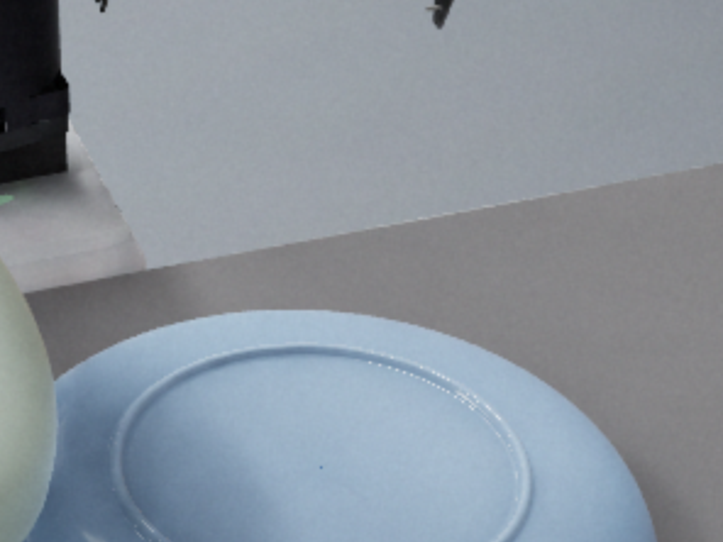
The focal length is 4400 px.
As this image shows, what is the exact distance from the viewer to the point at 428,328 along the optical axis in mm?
1356

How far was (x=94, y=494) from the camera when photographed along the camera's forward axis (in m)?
1.214

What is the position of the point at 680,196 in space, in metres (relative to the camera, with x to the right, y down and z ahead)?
(0.103, -0.024, 1.421)

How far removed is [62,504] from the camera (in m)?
1.211

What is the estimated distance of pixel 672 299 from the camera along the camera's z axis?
4.497ft

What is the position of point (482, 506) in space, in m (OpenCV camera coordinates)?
(0.034, 0.066, 1.223)

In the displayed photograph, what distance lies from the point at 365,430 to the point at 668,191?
0.697 ft

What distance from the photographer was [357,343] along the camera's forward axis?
1.284m

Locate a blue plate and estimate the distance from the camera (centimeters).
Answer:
(435, 513), 121.9 centimeters

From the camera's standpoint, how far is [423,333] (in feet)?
4.242

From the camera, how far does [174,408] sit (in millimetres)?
1250

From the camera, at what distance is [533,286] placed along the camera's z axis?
1376mm
